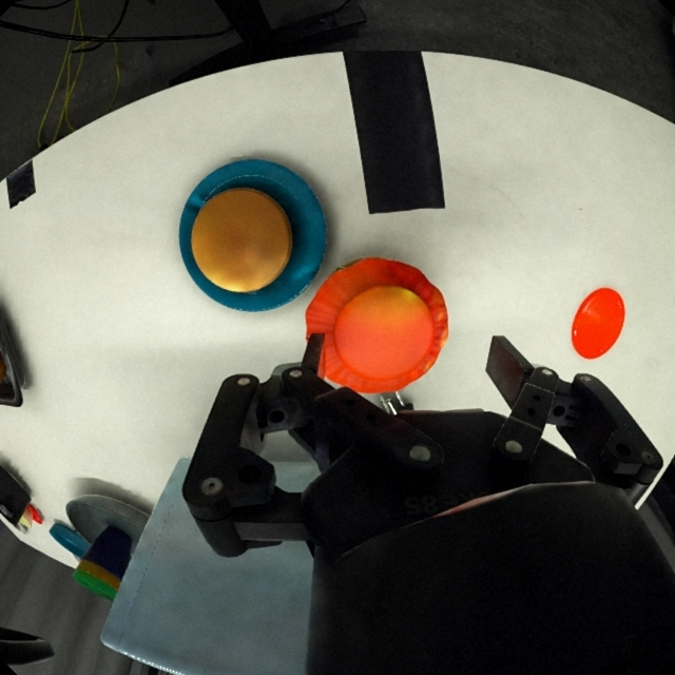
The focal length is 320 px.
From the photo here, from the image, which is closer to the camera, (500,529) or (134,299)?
(500,529)

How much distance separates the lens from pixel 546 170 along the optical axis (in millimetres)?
171

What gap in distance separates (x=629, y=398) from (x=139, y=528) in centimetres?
67.6

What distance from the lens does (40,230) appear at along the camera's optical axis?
0.608 ft

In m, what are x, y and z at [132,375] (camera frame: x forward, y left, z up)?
(0.244, 0.183, -0.034)

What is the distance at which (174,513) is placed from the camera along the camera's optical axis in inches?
7.32

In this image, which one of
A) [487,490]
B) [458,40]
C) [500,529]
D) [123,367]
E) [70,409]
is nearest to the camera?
[500,529]

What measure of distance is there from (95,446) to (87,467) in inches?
2.61

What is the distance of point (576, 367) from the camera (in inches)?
9.36

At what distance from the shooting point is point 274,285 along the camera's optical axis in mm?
204

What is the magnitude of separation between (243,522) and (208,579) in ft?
0.450

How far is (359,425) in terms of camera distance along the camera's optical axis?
0.082 meters

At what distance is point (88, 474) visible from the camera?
1.037ft

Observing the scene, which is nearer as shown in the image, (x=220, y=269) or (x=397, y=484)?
(x=397, y=484)

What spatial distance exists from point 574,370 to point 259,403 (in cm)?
27.9

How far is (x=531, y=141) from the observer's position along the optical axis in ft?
0.537

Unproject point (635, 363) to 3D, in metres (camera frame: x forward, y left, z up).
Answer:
(0.237, -0.318, -0.028)
